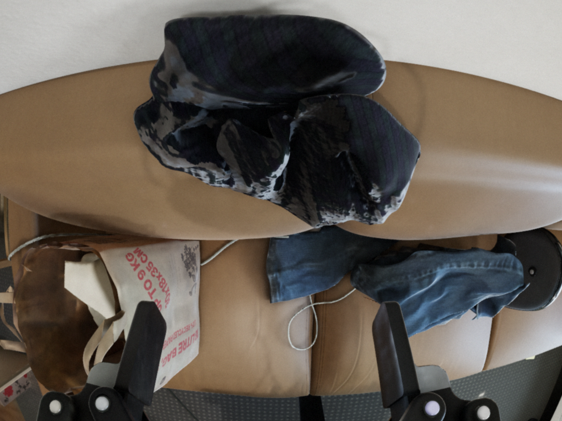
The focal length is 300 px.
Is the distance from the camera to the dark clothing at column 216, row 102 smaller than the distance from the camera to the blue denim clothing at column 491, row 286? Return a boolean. true
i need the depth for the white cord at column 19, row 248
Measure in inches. 17.7 in
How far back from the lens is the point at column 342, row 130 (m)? 0.202 m
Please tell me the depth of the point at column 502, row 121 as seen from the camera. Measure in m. 0.294 m
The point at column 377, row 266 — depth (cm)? 59.6 cm
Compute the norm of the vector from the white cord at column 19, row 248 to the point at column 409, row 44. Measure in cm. 74.2 cm
